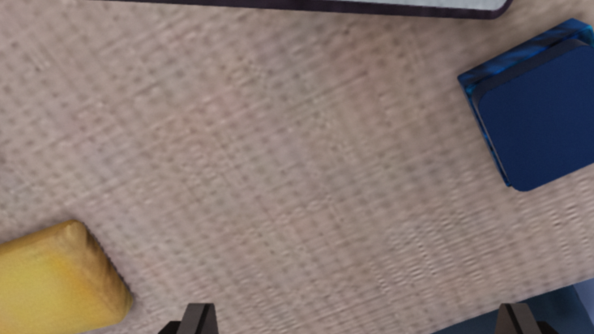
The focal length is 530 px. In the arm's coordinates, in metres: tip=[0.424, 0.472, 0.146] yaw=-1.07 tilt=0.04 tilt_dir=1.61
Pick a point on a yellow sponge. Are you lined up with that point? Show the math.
Yellow sponge: at (18, 307)
Where the gripper would land: (357, 137)
Gap right in the image: about -0.218 m
Gap up in the image: about -0.110 m
Image right, in the arm's axes = (cos(yaw), sin(yaw)) = (cos(-1.07), sin(-1.07)) = (0.480, -0.877)
Image up, in the arm's axes = (-sin(yaw), cos(yaw)) = (0.877, 0.480)
Move = gap right * image right + gap up * image up = -0.218 * (0.480, -0.877) + (-0.110) * (0.877, 0.480) = (-0.201, 0.138) m
Target = tip + move = (0.424, 0.472) + (-0.201, 0.138) = (0.223, 0.610) m
Length of the move = sqrt((-0.201)^2 + 0.138^2) = 0.244 m
Lined up (within 0.02 m)? 0.244 >= 0.02, so no
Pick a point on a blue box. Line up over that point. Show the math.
Blue box: at (529, 90)
Where the gripper would land: (357, 137)
Gap right in the image: about 0.081 m
Gap up in the image: about 0.040 m
Image right, in the arm's axes = (cos(yaw), sin(yaw)) = (cos(-1.07), sin(-1.07)) = (0.480, -0.877)
Image up, in the arm's axes = (-sin(yaw), cos(yaw)) = (0.877, 0.480)
Move = gap right * image right + gap up * image up = 0.081 * (0.480, -0.877) + 0.040 * (0.877, 0.480) = (0.074, -0.052) m
Target = tip + move = (0.424, 0.472) + (0.074, -0.052) = (0.498, 0.420) m
Length of the move = sqrt(0.074^2 + (-0.052)^2) = 0.090 m
Lined up to begin with (within 0.02 m)? 0.090 >= 0.02, so no
